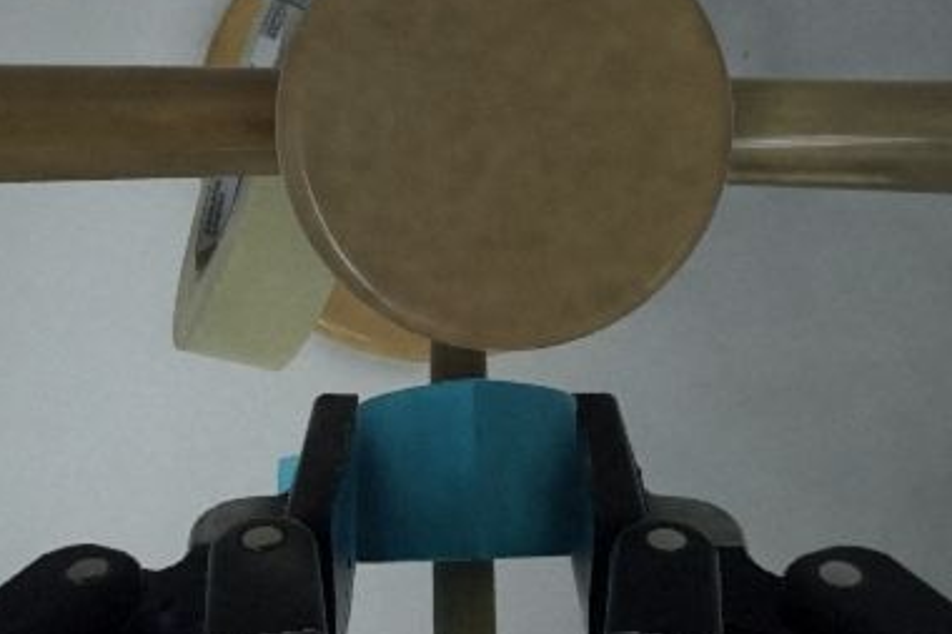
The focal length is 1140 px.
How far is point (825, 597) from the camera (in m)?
0.12
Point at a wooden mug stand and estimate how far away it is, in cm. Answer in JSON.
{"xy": [507, 66], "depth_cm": 5.5}
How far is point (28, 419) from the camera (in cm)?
39.8
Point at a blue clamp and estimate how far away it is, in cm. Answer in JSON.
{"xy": [424, 472], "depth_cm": 14.6}
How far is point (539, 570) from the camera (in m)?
0.41
